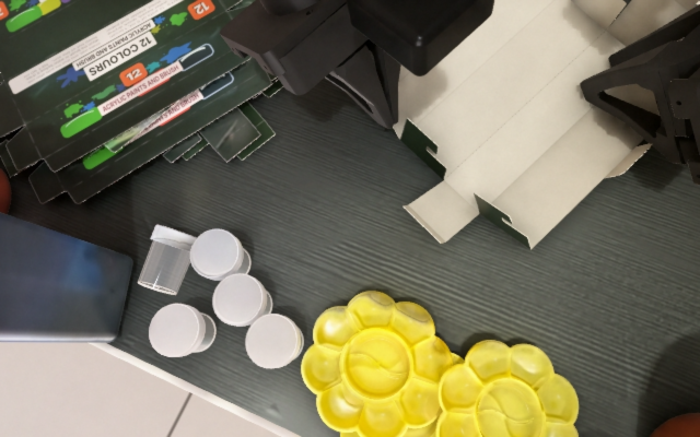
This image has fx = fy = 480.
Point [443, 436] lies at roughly 257 mm from the camera.
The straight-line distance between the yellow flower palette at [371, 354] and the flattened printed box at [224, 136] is 176 mm.
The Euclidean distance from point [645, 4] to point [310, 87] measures 235 mm.
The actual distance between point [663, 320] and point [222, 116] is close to 309 mm.
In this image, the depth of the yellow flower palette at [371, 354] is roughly 282 mm.
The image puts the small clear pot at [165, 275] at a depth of 290 mm.
